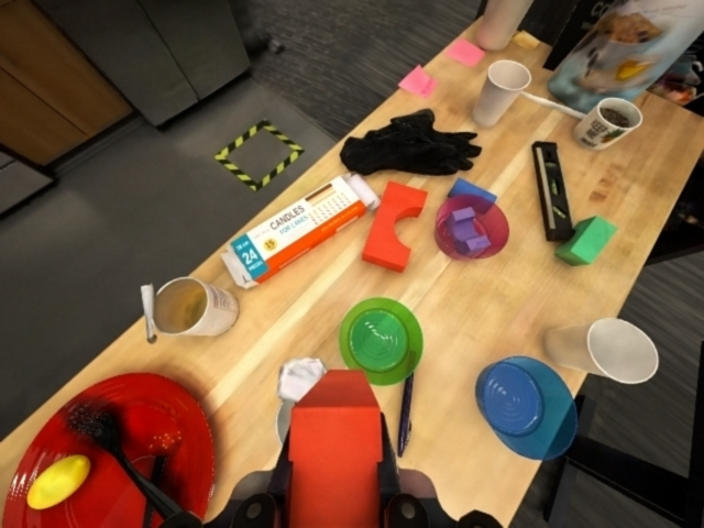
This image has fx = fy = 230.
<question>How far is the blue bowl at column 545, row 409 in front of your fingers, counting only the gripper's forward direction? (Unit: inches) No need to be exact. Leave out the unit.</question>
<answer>8</answer>
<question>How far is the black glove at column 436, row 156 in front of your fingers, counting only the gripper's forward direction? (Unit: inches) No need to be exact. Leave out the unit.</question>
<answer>13</answer>
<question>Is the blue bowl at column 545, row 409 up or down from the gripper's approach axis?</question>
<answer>down</answer>
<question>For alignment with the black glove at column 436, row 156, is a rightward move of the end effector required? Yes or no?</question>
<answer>yes</answer>
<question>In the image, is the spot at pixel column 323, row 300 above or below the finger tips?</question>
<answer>above</answer>
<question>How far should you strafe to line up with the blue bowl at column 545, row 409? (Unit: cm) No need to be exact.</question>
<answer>29 right</answer>
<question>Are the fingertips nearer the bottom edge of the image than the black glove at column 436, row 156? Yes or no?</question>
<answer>yes</answer>
